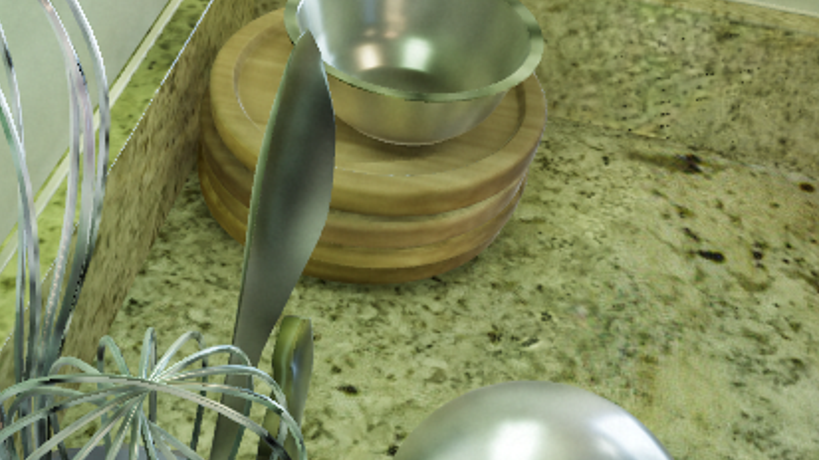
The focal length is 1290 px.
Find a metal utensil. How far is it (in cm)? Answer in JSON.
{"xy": [288, 165], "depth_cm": 38.5}
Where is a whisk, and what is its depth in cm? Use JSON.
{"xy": [131, 385], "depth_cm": 25.4}
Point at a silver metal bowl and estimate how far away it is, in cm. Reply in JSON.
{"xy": [395, 56], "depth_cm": 74.9}
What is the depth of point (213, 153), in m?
0.700
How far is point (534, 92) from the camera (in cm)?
74.3
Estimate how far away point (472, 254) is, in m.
0.735
